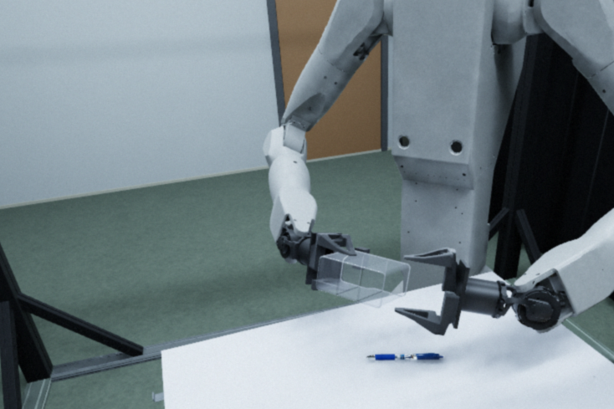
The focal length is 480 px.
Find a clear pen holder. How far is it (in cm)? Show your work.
Location: (357, 273)
Edges: (317, 267), (406, 289)
Apparent span = sqrt((406 - 317)^2 + (289 - 267)^2) = 92 px
Physical span ≈ 15.9 cm
Distance from the camera = focal length * physical span / apparent span = 480 * 15.9 / 92 = 83.0 cm
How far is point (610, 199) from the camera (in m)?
2.049
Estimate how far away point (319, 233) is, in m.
0.893
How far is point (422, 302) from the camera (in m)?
1.102
